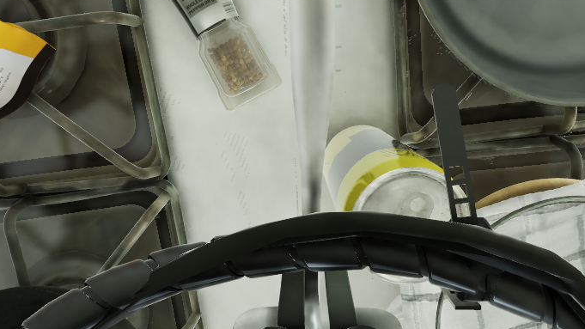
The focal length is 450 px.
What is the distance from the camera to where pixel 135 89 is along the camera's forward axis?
338 mm

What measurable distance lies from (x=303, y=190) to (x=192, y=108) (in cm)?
20.9

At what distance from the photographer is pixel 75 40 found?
334mm

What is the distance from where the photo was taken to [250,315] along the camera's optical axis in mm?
117

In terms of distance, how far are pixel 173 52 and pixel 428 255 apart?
0.263 meters

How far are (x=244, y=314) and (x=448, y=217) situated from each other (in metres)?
0.111

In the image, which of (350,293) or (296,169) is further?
(296,169)

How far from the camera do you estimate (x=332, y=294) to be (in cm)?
12.1

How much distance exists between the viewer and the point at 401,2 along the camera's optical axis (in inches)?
12.03

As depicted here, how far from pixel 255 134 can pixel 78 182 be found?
0.135 metres

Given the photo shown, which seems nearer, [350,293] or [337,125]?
[350,293]

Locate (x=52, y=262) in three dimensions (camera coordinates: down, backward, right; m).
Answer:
(0.082, -0.370, -0.200)

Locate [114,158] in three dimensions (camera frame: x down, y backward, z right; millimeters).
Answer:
(-4, -294, -116)

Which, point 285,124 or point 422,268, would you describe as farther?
point 285,124

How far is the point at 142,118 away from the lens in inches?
13.44

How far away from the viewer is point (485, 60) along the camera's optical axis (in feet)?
0.872

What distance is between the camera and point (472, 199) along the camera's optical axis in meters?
0.114
